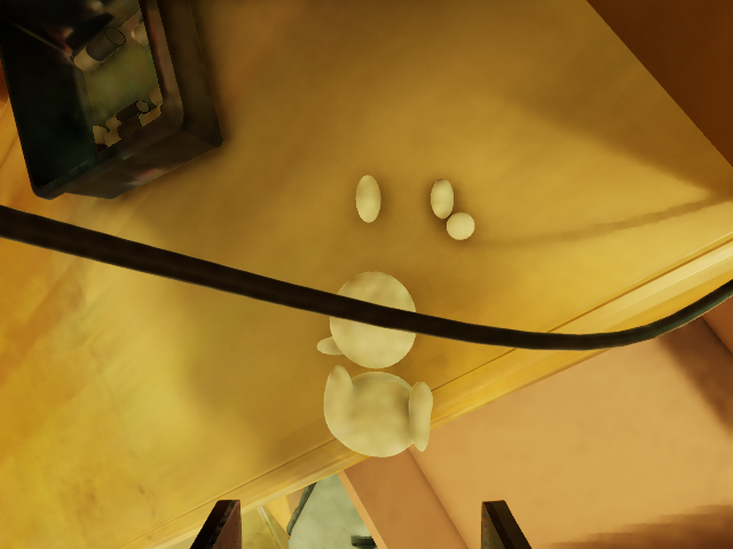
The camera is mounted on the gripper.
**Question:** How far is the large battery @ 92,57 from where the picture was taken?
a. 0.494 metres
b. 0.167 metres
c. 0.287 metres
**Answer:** c. 0.287 metres

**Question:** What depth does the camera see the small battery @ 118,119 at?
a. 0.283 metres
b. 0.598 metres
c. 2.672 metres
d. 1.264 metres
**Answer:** a. 0.283 metres

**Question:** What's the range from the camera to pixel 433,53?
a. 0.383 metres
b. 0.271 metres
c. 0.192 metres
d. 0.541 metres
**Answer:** c. 0.192 metres

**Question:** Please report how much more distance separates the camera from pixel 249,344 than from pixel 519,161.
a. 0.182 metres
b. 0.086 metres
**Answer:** b. 0.086 metres

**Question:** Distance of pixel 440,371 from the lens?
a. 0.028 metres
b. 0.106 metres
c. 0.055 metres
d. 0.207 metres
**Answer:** d. 0.207 metres

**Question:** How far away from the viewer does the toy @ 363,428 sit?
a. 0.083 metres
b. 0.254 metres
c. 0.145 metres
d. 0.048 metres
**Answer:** c. 0.145 metres

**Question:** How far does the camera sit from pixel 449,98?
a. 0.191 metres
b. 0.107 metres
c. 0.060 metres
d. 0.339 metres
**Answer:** a. 0.191 metres

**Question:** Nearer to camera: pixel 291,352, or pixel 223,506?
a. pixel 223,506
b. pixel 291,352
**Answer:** a. pixel 223,506

